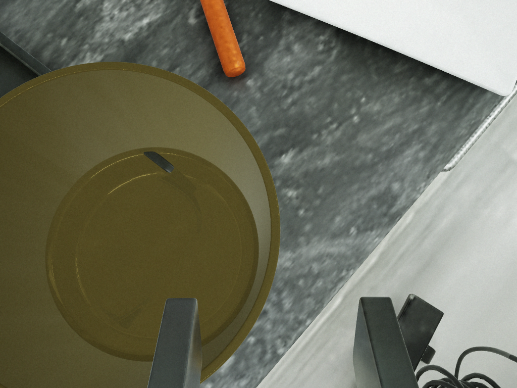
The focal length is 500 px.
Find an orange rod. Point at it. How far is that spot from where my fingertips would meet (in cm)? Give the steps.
Where the fingertips would meet: pixel (277, 325), depth ≈ 12.4 cm
Orange rod: pixel (227, 39), depth ≈ 26.2 cm
Ahead = object depth − fingertip depth = 26.2 − 12.4 = 13.8 cm
Right of the fingertips ≈ -2.1 cm
Down from the fingertips ≈ -11.3 cm
Total distance = √(ahead² + right² + down²) = √(13.8² + (-2.1)² + (-11.3)²) = 18.0 cm
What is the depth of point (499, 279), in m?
1.101
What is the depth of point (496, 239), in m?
1.119
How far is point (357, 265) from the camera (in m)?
0.251
